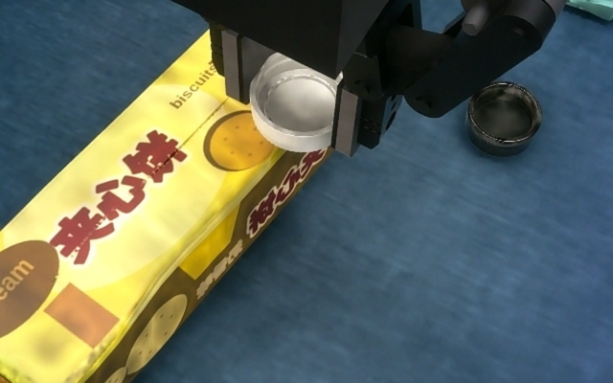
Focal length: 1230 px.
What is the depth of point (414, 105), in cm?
32.5
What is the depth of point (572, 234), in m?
0.443
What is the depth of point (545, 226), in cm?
44.4
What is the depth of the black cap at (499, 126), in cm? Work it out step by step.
Actual span ~ 2.9 cm
Endpoints: (490, 155), (514, 83)
Span in pixels = sqrt((514 - 490)**2 + (155 - 83)**2) = 76 px
Distance from the camera = focal length * actual span / span in pixels = 1230 * 2.9 / 76 = 46.9 cm
